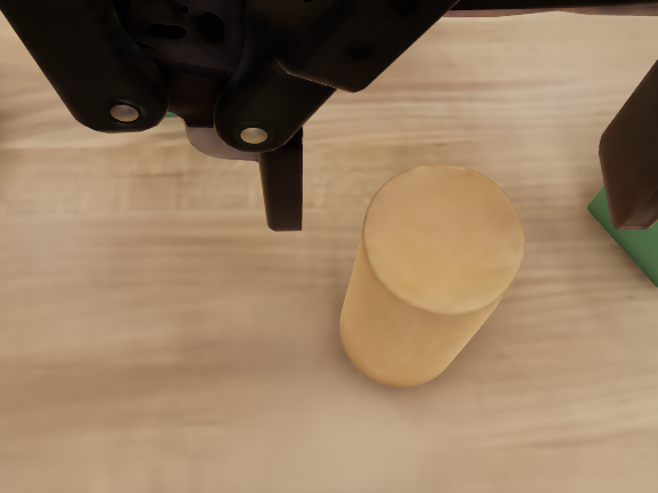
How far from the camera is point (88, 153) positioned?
275mm

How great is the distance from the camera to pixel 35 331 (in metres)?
0.250

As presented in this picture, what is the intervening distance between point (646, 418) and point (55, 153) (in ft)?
0.701

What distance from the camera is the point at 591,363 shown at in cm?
25.2

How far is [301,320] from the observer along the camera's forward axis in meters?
0.255

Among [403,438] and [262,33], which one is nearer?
[262,33]

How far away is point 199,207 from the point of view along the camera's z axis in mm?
269

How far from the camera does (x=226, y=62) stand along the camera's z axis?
115 mm

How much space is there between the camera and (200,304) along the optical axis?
256mm

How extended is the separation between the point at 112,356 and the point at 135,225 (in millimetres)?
46

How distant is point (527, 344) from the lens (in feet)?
0.834

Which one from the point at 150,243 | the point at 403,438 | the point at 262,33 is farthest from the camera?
the point at 150,243

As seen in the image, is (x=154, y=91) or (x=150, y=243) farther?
(x=150, y=243)

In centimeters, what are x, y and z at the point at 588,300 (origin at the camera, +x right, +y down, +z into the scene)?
(8.5, 1.8, 26.1)

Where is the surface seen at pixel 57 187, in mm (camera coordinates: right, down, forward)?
(-94, -20, 270)

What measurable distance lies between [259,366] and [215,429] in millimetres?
24

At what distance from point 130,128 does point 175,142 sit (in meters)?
0.165
